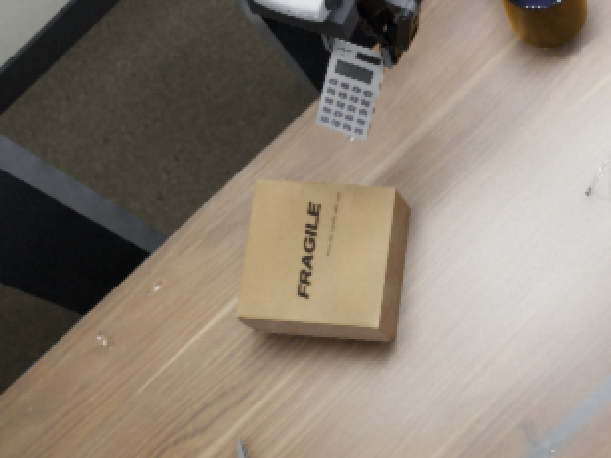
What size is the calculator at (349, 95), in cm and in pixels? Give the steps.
Actual span ≈ 8.7 cm
Endpoints: (340, 132), (362, 45)
Span in the image = √((362 − 340)² + (132 − 45)²) = 90 px
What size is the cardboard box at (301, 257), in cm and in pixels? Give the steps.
Actual span ≈ 17.0 cm
Endpoints: (244, 253), (404, 265)
Span in the image = √((404 − 244)² + (265 − 253)²) = 160 px
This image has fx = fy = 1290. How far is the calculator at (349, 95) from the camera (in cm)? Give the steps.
Depth = focal length × actual span / span in the image = 1290 × 8.7 / 90 = 124.7 cm
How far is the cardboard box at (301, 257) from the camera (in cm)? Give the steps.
Depth = focal length × actual span / span in the image = 1290 × 17.0 / 160 = 137.1 cm
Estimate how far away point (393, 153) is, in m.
1.440
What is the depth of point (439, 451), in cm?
137.0
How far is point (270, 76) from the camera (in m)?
2.426
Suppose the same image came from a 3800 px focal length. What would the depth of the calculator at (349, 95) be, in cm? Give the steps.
Depth = focal length × actual span / span in the image = 3800 × 8.7 / 90 = 367.3 cm
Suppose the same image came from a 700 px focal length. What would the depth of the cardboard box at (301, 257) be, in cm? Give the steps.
Depth = focal length × actual span / span in the image = 700 × 17.0 / 160 = 74.4 cm
